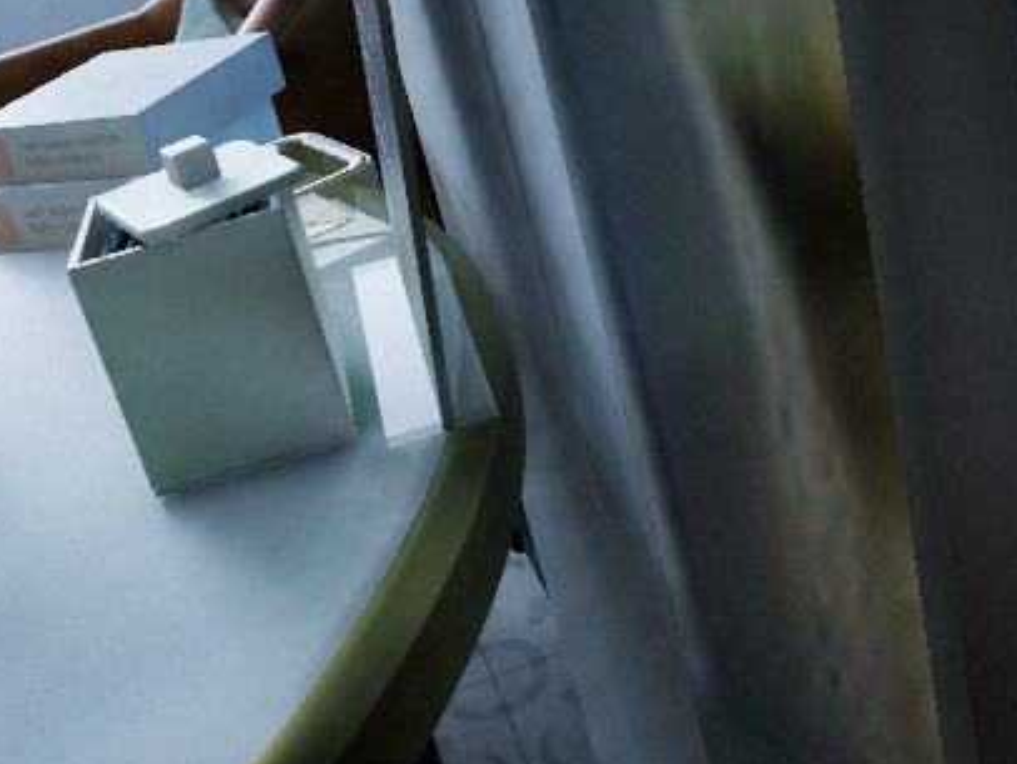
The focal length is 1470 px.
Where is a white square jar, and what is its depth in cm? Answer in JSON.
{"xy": [249, 311], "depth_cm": 46.1}
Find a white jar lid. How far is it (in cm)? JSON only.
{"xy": [204, 199], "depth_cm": 46.2}
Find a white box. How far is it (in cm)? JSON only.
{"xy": [166, 83], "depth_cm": 73.1}
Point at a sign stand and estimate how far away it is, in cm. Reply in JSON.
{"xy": [404, 306], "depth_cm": 56.1}
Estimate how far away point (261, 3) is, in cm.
104.6
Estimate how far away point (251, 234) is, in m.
0.453
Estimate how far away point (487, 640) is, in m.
1.539
